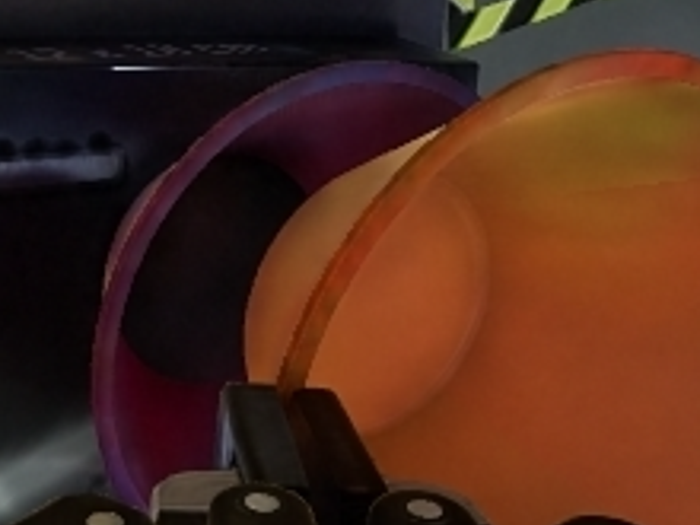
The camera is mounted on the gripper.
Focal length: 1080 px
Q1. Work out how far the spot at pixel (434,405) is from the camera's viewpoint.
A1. 10.0 inches

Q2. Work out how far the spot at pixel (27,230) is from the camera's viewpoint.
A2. 9.7 inches

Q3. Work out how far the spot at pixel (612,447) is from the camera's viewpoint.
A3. 9.6 inches

